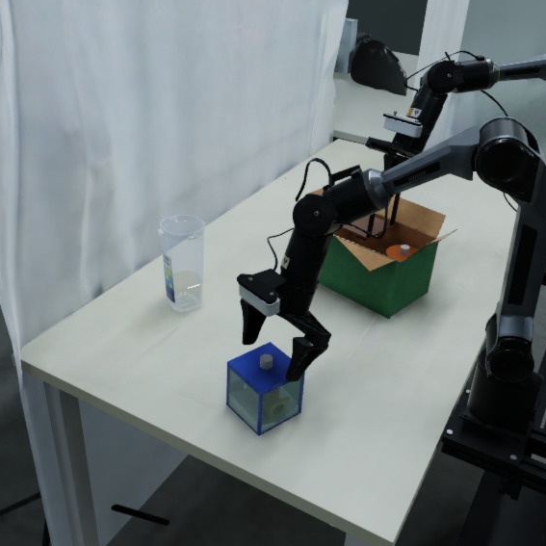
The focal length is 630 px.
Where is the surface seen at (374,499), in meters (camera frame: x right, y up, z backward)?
(0.137, -0.307, -0.852)

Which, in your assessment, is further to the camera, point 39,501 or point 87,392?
point 39,501

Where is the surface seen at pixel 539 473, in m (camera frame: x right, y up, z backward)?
(0.382, -0.287, -0.898)

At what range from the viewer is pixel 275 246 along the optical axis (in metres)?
1.45

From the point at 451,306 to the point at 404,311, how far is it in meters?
0.10

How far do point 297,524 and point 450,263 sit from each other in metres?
0.82

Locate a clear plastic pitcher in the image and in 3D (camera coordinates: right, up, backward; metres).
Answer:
(188,239), at (-0.150, 0.060, -1.113)

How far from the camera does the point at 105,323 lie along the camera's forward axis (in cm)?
116.2

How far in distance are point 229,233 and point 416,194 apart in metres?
0.58

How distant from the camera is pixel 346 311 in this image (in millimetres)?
1233

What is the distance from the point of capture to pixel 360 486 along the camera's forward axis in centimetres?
86.9

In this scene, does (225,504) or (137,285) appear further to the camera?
(225,504)

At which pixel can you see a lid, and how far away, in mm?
(262, 372), 932 mm

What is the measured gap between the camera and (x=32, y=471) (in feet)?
5.89

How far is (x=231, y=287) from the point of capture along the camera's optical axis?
4.222 ft

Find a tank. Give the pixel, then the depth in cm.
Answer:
(263, 407), 91.5 cm

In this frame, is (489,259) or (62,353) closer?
(62,353)

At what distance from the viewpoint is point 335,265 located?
1.26 m

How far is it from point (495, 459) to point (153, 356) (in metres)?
0.57

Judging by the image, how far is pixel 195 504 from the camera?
1.73 metres
